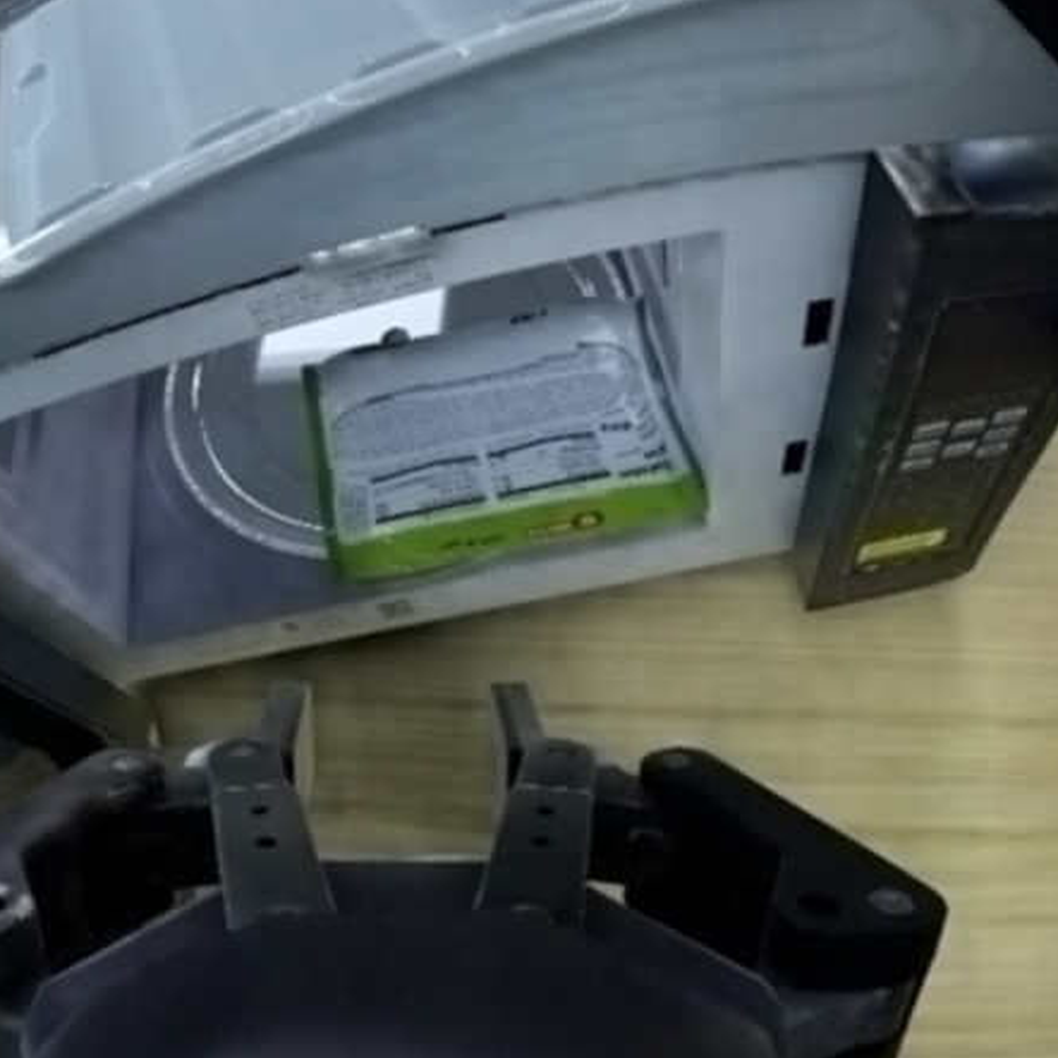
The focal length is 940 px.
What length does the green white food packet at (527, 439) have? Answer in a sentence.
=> My estimate is 15.5 cm.
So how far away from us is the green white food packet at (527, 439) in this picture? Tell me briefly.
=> 37.9 cm from the camera.
